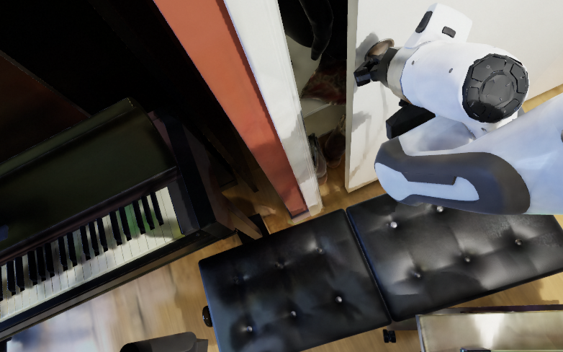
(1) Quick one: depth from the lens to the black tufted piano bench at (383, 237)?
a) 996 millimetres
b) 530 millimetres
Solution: a
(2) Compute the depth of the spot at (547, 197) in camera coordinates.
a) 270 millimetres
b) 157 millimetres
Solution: a
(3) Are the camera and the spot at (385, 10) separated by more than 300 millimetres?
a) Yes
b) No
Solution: a
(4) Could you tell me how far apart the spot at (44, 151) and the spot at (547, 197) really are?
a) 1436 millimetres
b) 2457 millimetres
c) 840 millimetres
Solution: c
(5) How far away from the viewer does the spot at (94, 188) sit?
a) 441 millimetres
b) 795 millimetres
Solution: b
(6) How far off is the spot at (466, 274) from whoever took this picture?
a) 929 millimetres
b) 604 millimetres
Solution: a
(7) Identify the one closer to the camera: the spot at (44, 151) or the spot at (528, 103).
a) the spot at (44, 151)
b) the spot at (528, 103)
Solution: a
